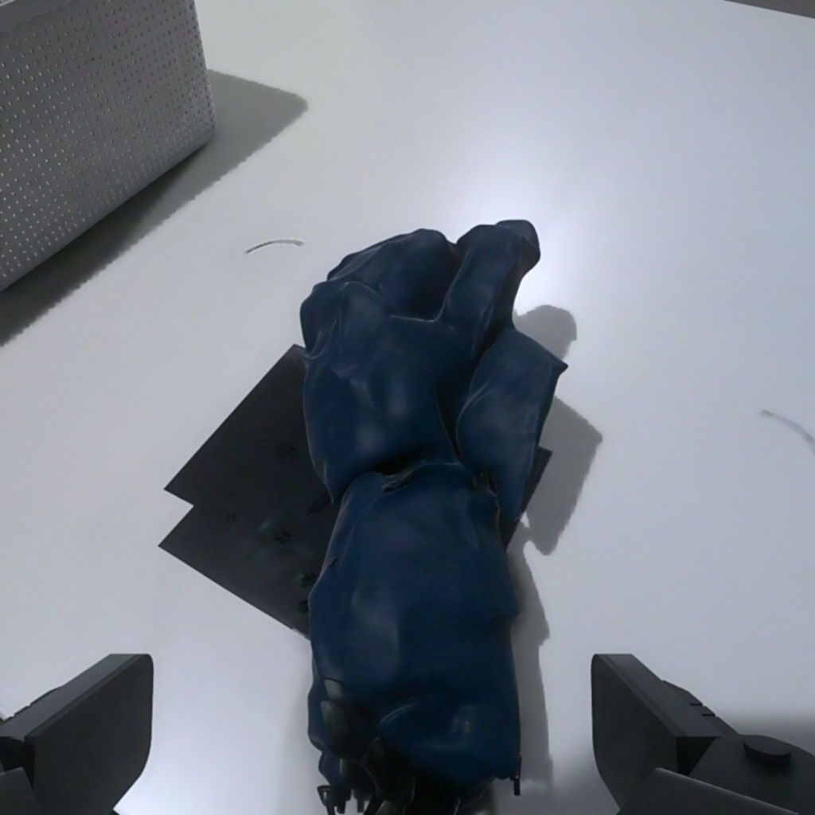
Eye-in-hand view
To aim at the point at (222, 403), where should the TCP go, across and up or down?
8.6 cm left, 7.4 cm up
Determine which is closer to the fingertips between the point at (525, 511) and the point at (35, 482).
the point at (525, 511)
Along the gripper's forward direction, how far do the fingertips have left to the point at (222, 403)?
around 17.3 cm
